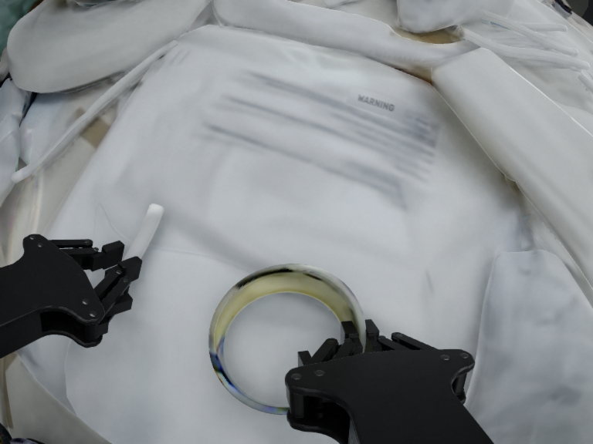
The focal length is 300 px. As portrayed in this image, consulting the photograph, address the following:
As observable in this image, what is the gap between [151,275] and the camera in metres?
0.218

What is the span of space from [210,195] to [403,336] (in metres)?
0.182

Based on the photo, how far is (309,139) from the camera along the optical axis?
0.269 m

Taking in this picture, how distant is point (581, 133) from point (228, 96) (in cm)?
40.8

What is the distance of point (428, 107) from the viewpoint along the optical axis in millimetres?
288

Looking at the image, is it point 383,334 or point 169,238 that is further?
point 169,238

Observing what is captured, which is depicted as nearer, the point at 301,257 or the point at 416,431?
the point at 416,431

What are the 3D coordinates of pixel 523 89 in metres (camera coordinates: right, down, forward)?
(0.267, -0.157, 0.264)

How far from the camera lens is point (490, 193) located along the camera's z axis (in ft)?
0.832

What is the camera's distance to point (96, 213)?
0.236 meters

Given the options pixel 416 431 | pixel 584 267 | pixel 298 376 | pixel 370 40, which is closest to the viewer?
pixel 416 431

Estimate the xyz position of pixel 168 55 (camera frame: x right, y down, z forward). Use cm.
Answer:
(-15.2, -19.9, 30.2)

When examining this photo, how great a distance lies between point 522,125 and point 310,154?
0.209 m

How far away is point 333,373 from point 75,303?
144 millimetres

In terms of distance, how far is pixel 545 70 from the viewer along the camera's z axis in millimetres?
302

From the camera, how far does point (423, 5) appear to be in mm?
328

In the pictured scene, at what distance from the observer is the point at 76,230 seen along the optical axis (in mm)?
229
